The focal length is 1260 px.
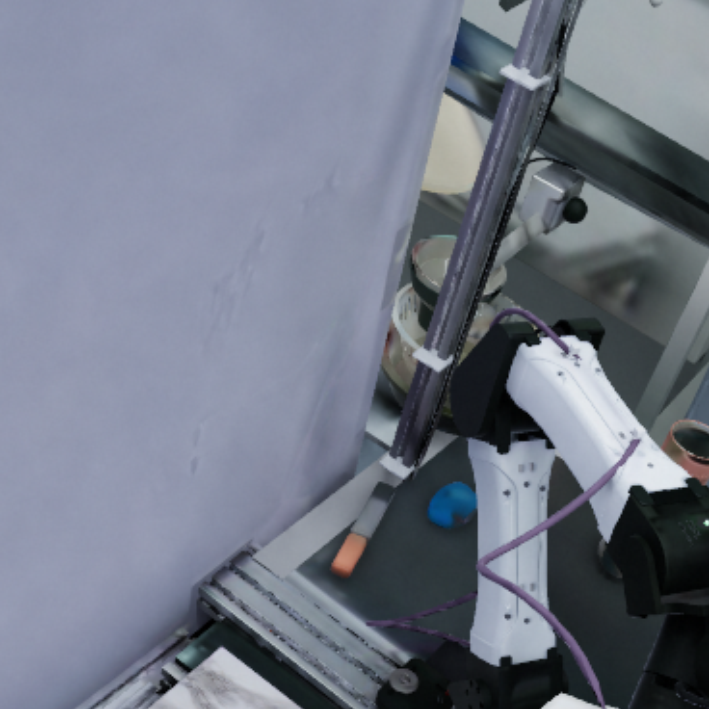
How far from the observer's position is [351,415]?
1421mm

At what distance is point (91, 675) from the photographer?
1.187 metres

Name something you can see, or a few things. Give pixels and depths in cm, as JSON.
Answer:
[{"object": "blue sponge", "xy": [455, 499], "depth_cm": 142.6}, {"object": "orange-grey utensil", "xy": [355, 548], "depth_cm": 133.8}, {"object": "dark flat rectangular panel", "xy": [634, 137], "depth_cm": 142.1}]

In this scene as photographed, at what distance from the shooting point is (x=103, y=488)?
1.030 meters

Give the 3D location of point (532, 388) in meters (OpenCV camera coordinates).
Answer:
(0.140, 0.026, 0.980)

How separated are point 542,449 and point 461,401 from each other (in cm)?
8.0

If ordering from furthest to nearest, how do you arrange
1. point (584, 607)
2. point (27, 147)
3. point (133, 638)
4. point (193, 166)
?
point (584, 607) > point (133, 638) > point (193, 166) > point (27, 147)

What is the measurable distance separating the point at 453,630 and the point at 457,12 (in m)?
0.614

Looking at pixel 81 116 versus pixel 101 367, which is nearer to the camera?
pixel 81 116

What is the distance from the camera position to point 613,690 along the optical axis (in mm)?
1277

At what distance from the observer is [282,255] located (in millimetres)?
1079

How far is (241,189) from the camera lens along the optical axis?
97.1 cm

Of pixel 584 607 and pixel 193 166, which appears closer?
pixel 193 166

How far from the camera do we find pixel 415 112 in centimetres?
115.4

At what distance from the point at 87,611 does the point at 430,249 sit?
68.5 centimetres

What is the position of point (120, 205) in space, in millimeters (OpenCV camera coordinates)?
(-154, -98, 855)

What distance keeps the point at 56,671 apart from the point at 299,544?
0.310 metres

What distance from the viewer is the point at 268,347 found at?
3.763 feet
